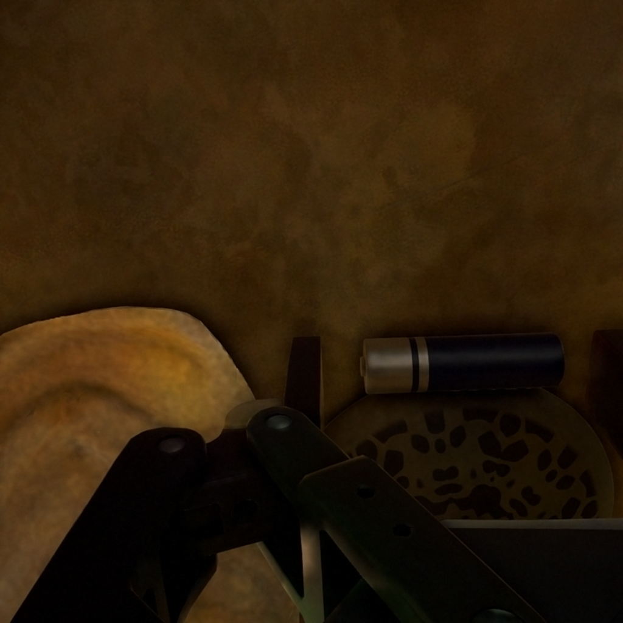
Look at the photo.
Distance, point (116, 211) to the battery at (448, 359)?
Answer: 8.9cm
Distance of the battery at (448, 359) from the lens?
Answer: 16.7cm
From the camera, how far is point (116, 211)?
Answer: 16.5cm
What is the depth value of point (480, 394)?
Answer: 17.8cm
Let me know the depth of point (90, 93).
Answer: 15.5cm
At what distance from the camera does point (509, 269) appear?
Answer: 17.2cm
